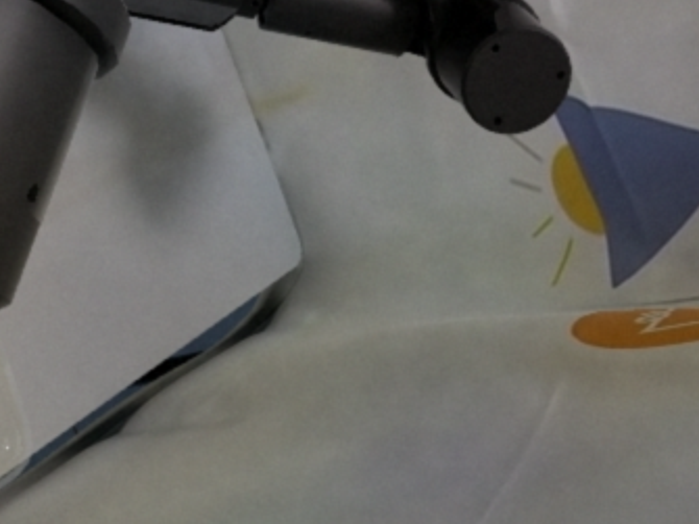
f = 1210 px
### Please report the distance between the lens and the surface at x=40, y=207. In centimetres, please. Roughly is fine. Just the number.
22

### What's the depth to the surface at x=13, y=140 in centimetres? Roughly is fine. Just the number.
20

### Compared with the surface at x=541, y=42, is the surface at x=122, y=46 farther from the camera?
no

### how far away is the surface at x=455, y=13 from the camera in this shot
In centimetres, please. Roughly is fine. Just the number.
64

